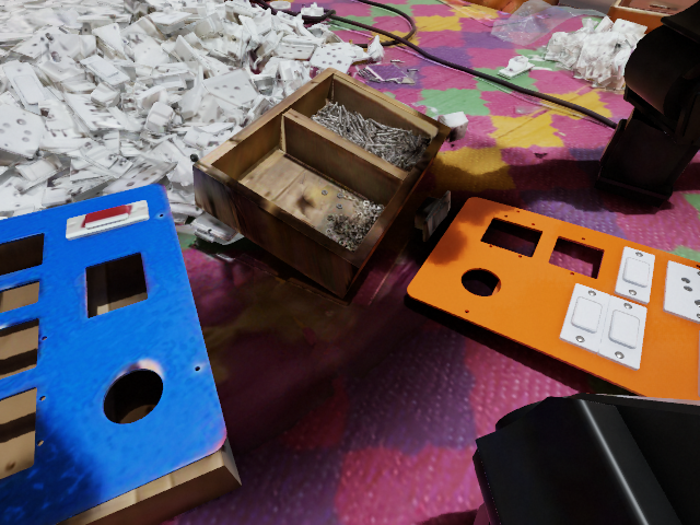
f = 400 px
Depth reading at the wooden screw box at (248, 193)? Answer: About 300 millimeters
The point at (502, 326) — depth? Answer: About 281 millimeters
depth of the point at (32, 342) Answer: About 285 millimeters
